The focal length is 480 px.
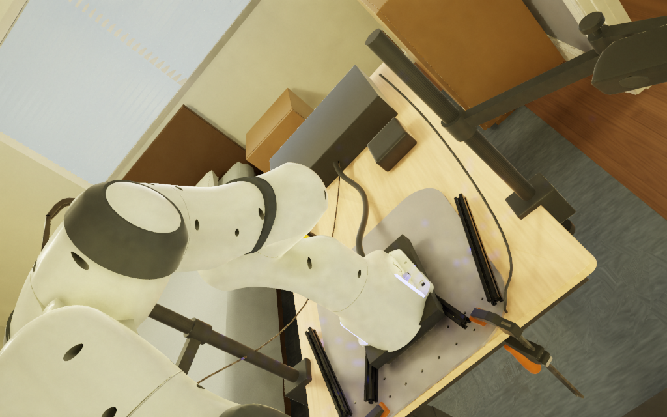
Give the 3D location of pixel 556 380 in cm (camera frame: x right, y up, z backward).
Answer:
(66.8, -51.4, -143.4)

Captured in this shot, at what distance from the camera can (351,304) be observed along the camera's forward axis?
0.803m

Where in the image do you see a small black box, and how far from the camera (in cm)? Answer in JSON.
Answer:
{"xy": [386, 143], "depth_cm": 128.9}

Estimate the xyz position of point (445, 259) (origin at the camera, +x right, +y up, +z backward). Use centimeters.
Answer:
(22.1, -10.1, -94.8)

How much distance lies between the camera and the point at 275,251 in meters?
0.719

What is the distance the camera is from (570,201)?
68.50 inches

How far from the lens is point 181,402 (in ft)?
1.104

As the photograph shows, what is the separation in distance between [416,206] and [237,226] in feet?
1.915

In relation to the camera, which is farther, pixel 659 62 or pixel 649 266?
pixel 649 266

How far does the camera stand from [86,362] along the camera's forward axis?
0.328m

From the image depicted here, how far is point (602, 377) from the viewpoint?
52.92 inches

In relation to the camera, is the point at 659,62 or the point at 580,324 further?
the point at 580,324

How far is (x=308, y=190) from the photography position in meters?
0.682

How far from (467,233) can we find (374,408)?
0.363m

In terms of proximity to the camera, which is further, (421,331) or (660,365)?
(660,365)

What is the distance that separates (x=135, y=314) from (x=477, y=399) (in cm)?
144.1

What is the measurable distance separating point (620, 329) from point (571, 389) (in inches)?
27.21

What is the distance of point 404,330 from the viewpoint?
846 mm
